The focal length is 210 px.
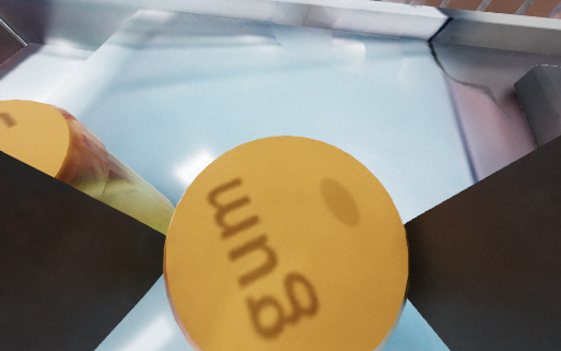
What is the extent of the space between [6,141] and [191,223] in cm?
7.1

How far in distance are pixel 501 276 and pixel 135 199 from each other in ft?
0.397

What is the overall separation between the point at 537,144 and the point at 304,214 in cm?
23.5

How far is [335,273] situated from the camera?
0.050 meters

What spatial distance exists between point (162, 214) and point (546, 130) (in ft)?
0.944

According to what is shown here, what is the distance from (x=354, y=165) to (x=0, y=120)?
12.1 centimetres

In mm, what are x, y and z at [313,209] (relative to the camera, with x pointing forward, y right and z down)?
(58, 9, 9)

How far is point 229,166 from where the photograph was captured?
0.065 metres

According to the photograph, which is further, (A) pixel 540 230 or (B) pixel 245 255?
(B) pixel 245 255

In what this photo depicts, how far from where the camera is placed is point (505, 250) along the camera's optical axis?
0.034 meters

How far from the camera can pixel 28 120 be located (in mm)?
74

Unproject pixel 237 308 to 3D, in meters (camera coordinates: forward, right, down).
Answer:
(0.047, -0.009, 0.030)

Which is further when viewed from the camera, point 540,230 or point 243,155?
point 243,155

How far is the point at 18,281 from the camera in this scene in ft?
0.108

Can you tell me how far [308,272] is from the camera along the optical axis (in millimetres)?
50

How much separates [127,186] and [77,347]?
2.57 inches

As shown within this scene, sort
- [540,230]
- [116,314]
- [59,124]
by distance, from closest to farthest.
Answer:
[540,230] < [116,314] < [59,124]

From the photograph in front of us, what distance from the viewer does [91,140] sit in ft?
0.255

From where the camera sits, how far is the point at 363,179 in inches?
2.45

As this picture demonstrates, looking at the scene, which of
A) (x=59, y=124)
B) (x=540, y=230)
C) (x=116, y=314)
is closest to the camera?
(x=540, y=230)

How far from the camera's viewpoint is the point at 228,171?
0.064m

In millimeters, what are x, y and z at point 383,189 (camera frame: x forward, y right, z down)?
(61, 30, 4)
